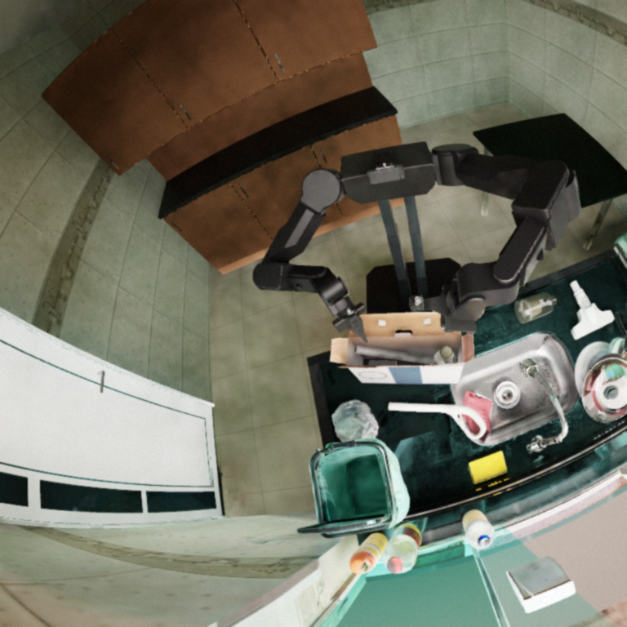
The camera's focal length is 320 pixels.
Input: What's the z-distance of the bin at pixel x=325, y=531 from the camera? Say it as you would aloud.
Output: forty-nine centimetres
Input: What's the z-distance of the blue-capped bottle at pixel x=478, y=520 from the camera? Say it as you would aloud.
Output: fifty-four centimetres
Input: What's the z-distance of the yellow sponge at pixel x=487, y=464 from the camera? Say it as you would aloud.
Output: seventy-nine centimetres
